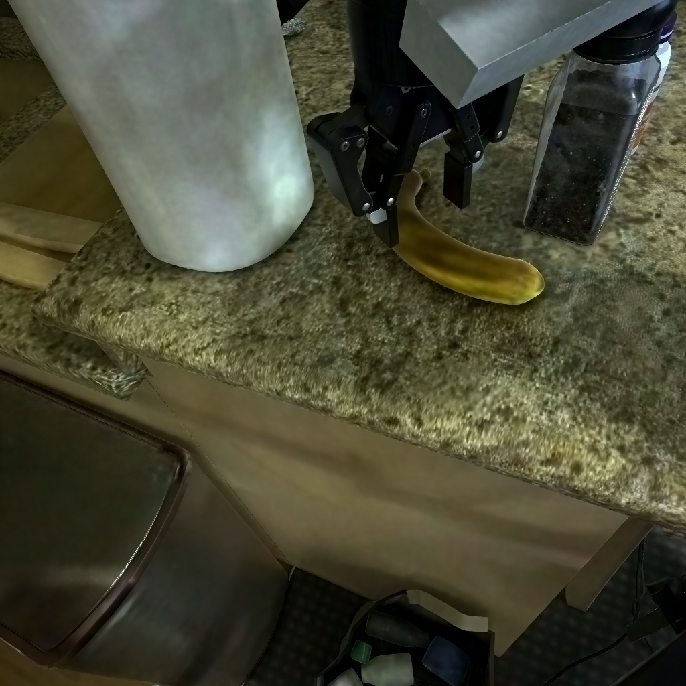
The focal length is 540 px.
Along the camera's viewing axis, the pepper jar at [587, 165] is 13.9 inches out.
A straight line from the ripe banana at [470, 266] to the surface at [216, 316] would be 7.5 inches long.
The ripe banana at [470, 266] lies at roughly 14.4 inches from the camera.
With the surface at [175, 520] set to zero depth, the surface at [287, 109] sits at -11.2 inches.
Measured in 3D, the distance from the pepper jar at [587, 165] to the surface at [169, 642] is 30.5 inches.
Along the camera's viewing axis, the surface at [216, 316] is 16.0 inches out.
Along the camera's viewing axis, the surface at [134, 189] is 15.1 inches out.
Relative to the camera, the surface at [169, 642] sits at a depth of 29.5 inches.
